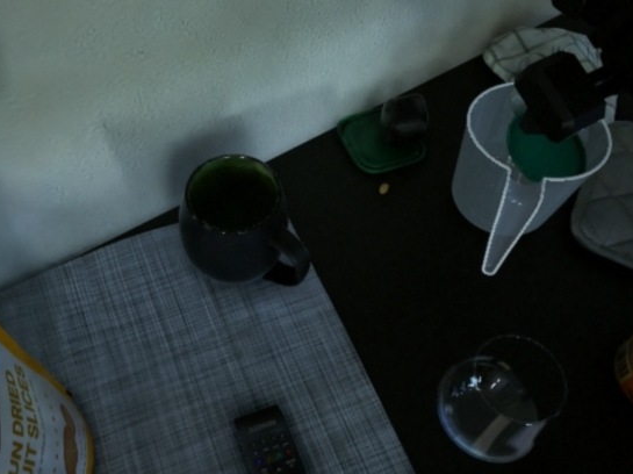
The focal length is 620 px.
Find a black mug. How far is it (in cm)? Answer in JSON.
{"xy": [221, 225], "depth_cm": 65.4}
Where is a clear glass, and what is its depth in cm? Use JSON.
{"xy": [505, 397], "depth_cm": 56.0}
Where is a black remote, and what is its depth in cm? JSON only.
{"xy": [266, 431], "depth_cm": 52.9}
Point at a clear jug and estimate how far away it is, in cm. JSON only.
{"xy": [511, 200], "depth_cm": 57.4}
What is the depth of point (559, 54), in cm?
47.6
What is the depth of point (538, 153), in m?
0.608
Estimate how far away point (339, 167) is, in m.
0.717
